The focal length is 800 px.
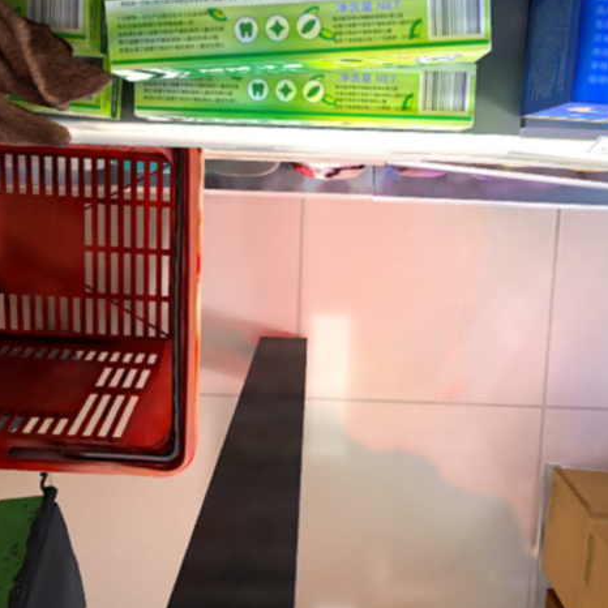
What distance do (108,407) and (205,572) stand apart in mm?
188

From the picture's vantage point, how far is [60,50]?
38.9 cm

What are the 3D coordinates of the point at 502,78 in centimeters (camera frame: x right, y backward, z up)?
(12.0, -47.9, 13.6)

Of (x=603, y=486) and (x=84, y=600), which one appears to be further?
(x=603, y=486)

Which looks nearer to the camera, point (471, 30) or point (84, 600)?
point (84, 600)

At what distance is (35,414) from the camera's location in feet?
2.602

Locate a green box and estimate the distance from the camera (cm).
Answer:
(240, 97), 43.7 cm

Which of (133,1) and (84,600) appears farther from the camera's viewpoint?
(133,1)

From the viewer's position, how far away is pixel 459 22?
38.5 cm

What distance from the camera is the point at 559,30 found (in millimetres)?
411

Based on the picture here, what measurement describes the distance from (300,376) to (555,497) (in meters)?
0.787

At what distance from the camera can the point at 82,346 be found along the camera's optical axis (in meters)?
0.952

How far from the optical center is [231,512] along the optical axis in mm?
921

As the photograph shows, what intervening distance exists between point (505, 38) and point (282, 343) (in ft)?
4.614

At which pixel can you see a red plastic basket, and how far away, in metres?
[33,232], 0.930 metres

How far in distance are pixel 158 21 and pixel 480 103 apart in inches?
7.95

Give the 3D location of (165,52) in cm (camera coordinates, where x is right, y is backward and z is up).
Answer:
(-6.8, -38.9, 12.3)

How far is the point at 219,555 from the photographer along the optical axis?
817mm

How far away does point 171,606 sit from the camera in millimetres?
719
